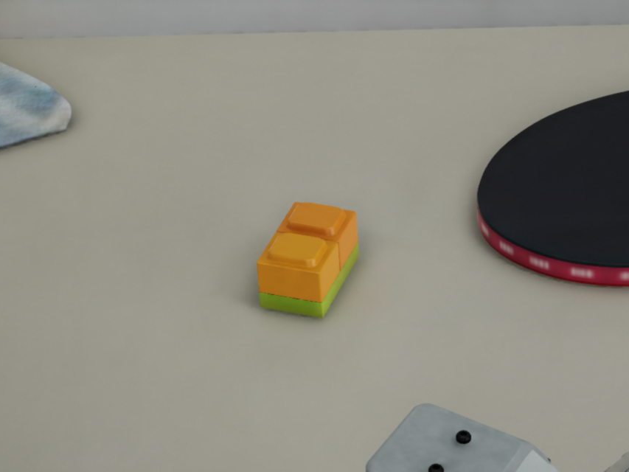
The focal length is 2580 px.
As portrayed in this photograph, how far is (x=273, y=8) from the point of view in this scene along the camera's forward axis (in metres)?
1.46

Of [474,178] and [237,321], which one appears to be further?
[474,178]

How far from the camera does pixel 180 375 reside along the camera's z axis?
47.93 inches

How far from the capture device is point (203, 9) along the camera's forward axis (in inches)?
57.59

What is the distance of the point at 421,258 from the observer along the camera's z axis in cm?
128.3

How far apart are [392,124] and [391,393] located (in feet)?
0.75

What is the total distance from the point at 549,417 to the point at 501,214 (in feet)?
0.47

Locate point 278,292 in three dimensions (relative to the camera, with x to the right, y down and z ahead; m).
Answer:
(-0.017, 0.027, 1.246)

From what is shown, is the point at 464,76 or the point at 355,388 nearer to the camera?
the point at 355,388

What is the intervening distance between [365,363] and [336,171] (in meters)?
0.16

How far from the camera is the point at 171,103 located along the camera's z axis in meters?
1.41

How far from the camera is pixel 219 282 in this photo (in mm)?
1276

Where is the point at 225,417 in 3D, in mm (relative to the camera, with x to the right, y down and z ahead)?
(-41, 83, 1190)

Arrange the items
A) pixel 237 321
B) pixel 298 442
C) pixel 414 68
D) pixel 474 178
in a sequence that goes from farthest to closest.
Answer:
pixel 414 68 → pixel 474 178 → pixel 237 321 → pixel 298 442

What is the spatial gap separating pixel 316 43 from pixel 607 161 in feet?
0.71

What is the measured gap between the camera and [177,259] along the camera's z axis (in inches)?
50.93

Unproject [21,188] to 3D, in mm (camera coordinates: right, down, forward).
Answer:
(-154, -25, 1354)

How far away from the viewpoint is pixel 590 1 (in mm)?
1447

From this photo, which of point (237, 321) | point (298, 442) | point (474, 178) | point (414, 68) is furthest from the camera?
point (414, 68)

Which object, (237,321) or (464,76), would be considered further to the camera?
(464,76)

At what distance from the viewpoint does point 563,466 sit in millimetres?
1148

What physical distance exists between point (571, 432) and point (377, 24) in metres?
0.37

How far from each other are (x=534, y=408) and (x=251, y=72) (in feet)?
1.09
